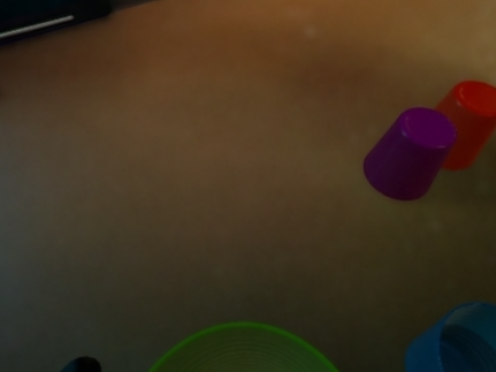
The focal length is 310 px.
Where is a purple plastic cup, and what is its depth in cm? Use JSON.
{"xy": [394, 169], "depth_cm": 33.2}
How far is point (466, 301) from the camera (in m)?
0.29
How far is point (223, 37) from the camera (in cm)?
54.3
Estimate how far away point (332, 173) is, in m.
0.38
